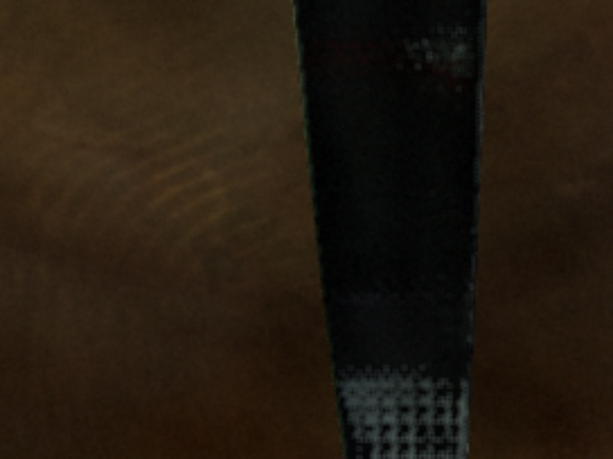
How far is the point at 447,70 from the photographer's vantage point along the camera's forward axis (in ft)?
0.253

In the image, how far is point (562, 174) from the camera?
0.511 feet

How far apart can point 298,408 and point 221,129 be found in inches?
1.93

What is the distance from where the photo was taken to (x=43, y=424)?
0.186 m

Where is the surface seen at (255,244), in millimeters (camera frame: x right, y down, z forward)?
(-7, 2, 170)

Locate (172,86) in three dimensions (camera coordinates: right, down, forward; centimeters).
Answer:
(-1.5, -1.7, 14.9)

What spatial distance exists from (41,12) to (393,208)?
0.071 m

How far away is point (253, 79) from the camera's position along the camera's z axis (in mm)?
147

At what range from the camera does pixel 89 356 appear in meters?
0.180

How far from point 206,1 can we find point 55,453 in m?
0.079

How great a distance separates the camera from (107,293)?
0.175 meters

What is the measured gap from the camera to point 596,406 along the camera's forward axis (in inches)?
6.95

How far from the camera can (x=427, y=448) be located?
0.311 feet

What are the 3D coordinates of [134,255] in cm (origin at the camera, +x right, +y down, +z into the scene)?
(-2.2, 0.3, 17.2)

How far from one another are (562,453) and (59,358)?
0.233 ft

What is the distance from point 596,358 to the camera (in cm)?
17.3
